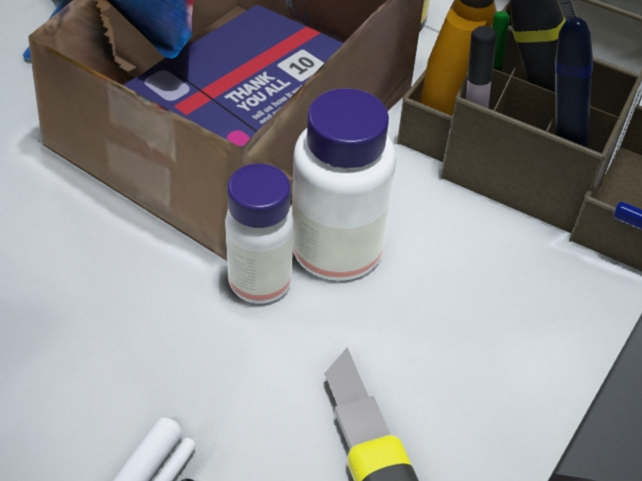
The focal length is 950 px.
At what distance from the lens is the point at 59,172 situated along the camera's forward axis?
2.052 ft

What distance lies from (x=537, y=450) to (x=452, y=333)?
84mm

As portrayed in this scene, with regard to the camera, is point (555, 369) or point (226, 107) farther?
point (226, 107)

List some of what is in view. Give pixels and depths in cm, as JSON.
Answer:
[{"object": "white cylinder", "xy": [150, 454], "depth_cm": 48.6}]

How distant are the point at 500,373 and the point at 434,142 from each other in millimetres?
174

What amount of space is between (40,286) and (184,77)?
17.5 cm

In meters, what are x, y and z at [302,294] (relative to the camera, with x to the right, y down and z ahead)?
(-0.011, 0.032, 0.570)

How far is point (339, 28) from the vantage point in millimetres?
697

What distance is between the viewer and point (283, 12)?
722mm

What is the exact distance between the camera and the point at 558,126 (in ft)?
1.842

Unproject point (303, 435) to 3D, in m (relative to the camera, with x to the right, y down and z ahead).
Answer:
(-0.009, 0.104, 0.510)

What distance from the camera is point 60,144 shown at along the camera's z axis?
0.625m

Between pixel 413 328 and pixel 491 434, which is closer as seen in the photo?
pixel 491 434

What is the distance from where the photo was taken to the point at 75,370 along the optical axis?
20.84 inches

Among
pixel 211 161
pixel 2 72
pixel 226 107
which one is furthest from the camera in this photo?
pixel 2 72

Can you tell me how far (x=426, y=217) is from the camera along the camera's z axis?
613mm

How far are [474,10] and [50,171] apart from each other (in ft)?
0.964

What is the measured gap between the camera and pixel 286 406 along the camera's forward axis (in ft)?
1.707
